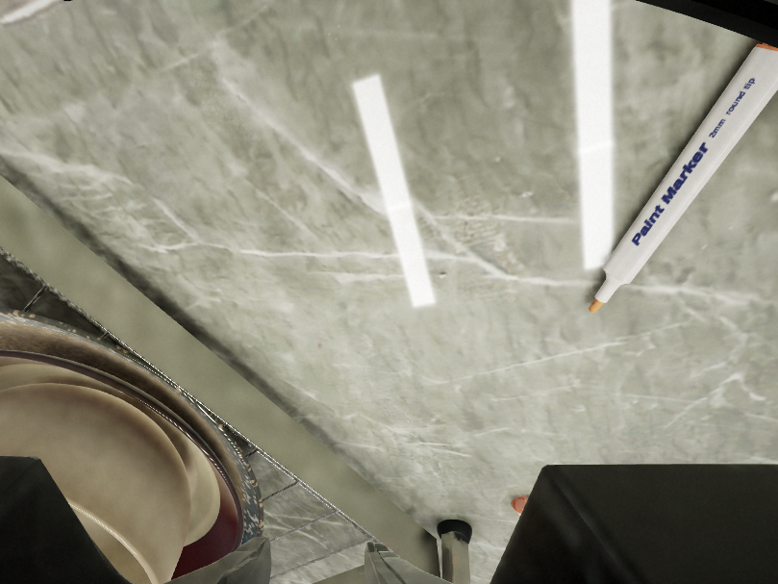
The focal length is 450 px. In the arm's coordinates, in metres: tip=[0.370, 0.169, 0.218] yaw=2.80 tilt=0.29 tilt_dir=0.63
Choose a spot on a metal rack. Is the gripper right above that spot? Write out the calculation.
Metal rack: at (256, 418)
Where the gripper would land: (359, 294)
Error right in the picture ≈ -0.051 m
Error up in the picture ≈ -0.067 m
Picture right, in the arm's axes = (cos(yaw), sin(yaw)) = (cos(2.80), sin(2.80)) = (-0.942, 0.335)
Picture up, in the arm's axes = (-sin(yaw), cos(yaw)) = (-0.335, -0.942)
Move = error right × picture right + error up × picture up = -0.051 × (-0.942, 0.335) + (-0.067) × (-0.335, -0.942) = (0.070, 0.046) m
Goal = tip + move = (0.370, 0.169) + (0.070, 0.046) = (0.440, 0.215) m
Distance to move = √(0.070² + 0.046²) = 0.084 m
Lined up (within 0.02 m)? 0.084 ≥ 0.02, so no
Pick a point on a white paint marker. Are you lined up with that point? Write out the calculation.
White paint marker: at (678, 185)
Where the gripper would land: (359, 294)
Error right in the picture ≈ 0.116 m
Error up in the picture ≈ 0.068 m
Picture right, in the arm's axes = (cos(yaw), sin(yaw)) = (cos(2.80), sin(2.80)) = (-0.942, 0.335)
Picture up, in the arm's axes = (-sin(yaw), cos(yaw)) = (-0.335, -0.942)
Move = error right × picture right + error up × picture up = 0.116 × (-0.942, 0.335) + 0.068 × (-0.335, -0.942) = (-0.132, -0.025) m
Goal = tip + move = (0.370, 0.169) + (-0.132, -0.025) = (0.238, 0.144) m
Distance to move = √((-0.132)² + (-0.025)²) = 0.134 m
Lined up (within 0.02 m)? 0.134 ≥ 0.02, so no
